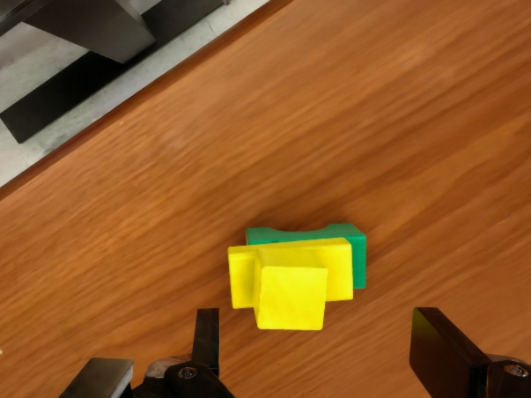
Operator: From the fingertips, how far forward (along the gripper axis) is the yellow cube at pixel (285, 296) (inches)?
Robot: The yellow cube at pixel (285, 296) lies ahead of the gripper tips, along the gripper axis, by 1.8 inches.
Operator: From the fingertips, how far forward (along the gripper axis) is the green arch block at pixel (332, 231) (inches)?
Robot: The green arch block at pixel (332, 231) lies ahead of the gripper tips, along the gripper axis, by 4.0 inches.
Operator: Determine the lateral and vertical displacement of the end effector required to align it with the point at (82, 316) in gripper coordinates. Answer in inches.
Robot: The sideways and vertical offset from the gripper's axis to the point at (82, 316) is 4.5 inches left and 2.1 inches down.
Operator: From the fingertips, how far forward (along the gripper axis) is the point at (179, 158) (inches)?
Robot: The point at (179, 158) lies ahead of the gripper tips, along the gripper axis, by 4.8 inches.
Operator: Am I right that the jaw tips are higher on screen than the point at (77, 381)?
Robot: Yes.
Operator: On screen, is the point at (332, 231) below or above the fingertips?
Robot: In the shot, the point at (332, 231) is above the fingertips.
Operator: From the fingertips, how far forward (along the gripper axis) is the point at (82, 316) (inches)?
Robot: The point at (82, 316) lies ahead of the gripper tips, along the gripper axis, by 4.6 inches.
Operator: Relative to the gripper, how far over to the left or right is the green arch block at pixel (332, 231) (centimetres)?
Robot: Laterally, the green arch block at pixel (332, 231) lies away from the gripper tips by 2.9 centimetres right.
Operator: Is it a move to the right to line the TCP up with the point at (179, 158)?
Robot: no
